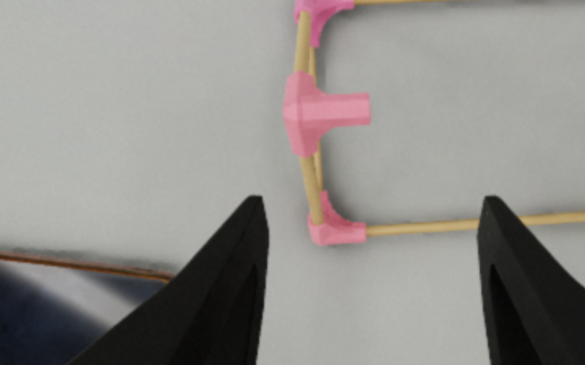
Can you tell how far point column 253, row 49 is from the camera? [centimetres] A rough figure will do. 25 centimeters
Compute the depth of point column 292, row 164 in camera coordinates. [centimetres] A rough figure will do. 25 centimeters
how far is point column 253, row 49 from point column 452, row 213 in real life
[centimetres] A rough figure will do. 12 centimeters
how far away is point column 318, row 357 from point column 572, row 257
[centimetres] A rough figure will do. 13 centimeters
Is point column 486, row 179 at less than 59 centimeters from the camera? yes
